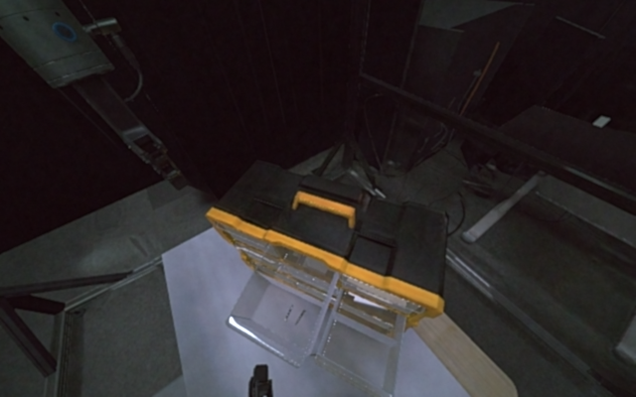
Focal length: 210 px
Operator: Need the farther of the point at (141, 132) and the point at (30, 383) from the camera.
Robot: the point at (30, 383)
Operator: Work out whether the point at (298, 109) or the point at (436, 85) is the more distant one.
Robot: the point at (298, 109)
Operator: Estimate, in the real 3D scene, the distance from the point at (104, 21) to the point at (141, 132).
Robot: 0.4 ft
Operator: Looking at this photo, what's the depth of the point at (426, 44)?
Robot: 3.9 ft
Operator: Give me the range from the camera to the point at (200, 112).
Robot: 4.1 ft
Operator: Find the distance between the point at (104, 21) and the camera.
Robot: 0.7 ft
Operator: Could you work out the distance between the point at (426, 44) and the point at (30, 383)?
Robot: 9.3 ft
